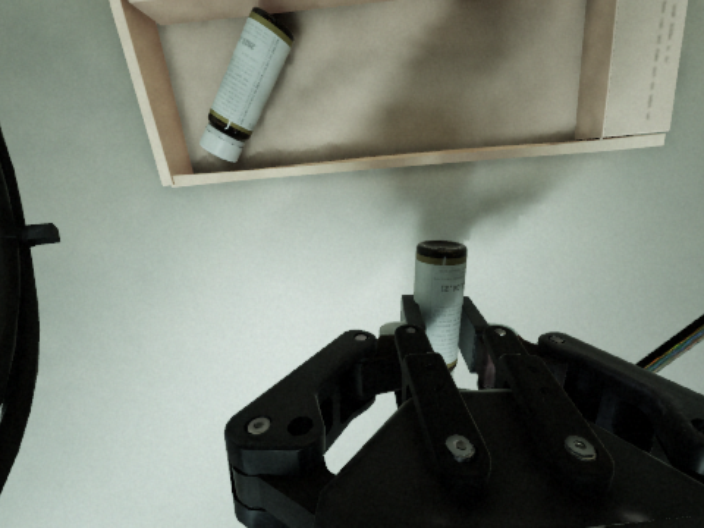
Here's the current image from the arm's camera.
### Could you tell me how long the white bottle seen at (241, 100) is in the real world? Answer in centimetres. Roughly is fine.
7 cm.

